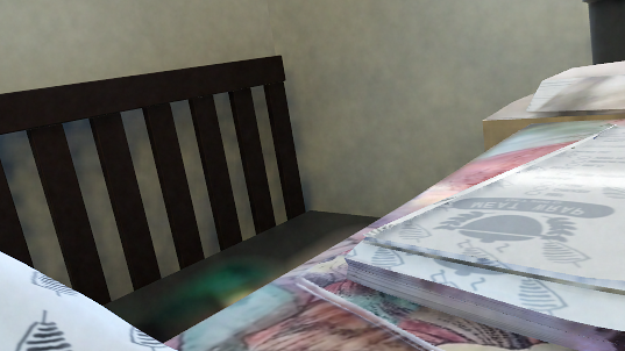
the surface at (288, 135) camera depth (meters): 1.72
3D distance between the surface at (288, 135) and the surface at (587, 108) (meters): 1.23
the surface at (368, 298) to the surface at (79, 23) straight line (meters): 1.28
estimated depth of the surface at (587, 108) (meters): 0.55
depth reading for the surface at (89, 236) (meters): 1.27
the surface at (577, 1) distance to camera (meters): 1.12
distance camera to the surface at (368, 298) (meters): 0.24
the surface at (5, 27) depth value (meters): 1.20
